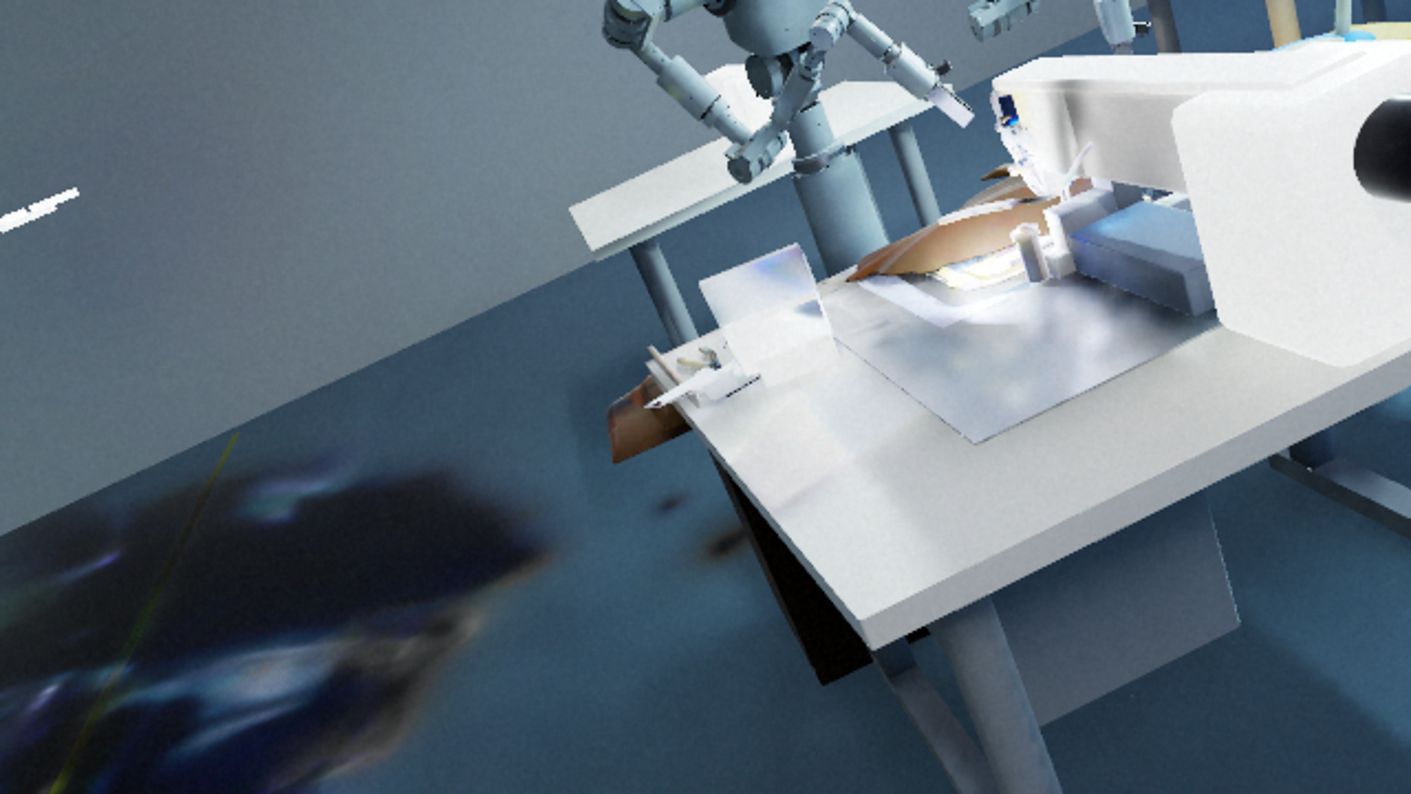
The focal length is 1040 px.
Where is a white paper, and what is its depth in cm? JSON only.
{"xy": [713, 382], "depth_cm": 175.0}
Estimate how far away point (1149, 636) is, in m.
1.466
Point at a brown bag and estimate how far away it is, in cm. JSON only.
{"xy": [631, 440], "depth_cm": 206.7}
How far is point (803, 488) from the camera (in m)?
1.357
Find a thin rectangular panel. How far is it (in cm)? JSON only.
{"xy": [746, 309], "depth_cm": 165.3}
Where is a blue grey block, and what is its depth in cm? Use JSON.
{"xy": [1103, 248], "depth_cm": 148.7}
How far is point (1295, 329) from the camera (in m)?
1.139
